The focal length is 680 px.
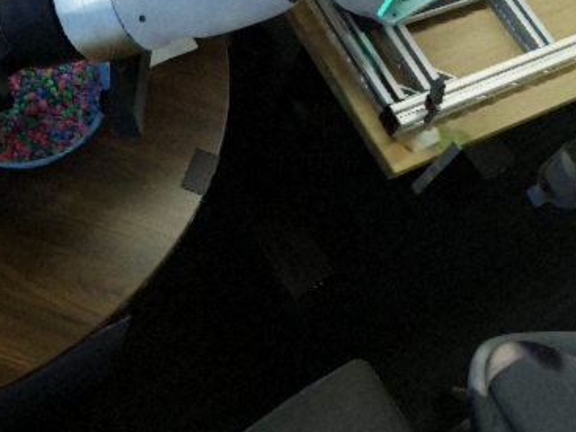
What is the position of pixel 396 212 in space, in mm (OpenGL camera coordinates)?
(315, 10, -2015)

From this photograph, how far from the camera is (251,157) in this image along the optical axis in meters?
1.682

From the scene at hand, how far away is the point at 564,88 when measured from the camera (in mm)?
1203

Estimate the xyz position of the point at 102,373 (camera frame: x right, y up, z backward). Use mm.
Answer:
(-389, -328, -1433)

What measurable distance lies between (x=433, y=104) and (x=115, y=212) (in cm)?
55.8

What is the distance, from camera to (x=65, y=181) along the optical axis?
67.6 cm

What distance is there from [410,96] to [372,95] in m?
0.059

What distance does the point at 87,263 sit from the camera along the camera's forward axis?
2.132 feet

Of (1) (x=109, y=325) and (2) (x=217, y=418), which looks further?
(2) (x=217, y=418)

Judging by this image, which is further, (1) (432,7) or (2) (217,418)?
(2) (217,418)

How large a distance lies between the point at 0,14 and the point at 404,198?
1.649 metres

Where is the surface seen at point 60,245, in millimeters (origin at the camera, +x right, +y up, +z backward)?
(-218, -28, -650)

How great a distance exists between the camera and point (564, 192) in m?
0.436

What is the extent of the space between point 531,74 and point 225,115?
24.88 inches

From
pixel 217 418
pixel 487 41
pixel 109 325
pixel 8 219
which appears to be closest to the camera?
pixel 8 219

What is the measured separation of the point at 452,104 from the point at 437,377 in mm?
979

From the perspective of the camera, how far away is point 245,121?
1.996 meters

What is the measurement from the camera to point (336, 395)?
1351mm

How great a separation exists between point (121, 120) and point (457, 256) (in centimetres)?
160.2

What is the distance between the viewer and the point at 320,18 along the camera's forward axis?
1.118m

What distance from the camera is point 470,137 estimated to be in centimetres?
111.2

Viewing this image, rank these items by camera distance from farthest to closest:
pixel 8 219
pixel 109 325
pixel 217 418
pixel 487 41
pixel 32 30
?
pixel 217 418 > pixel 487 41 > pixel 109 325 > pixel 8 219 > pixel 32 30
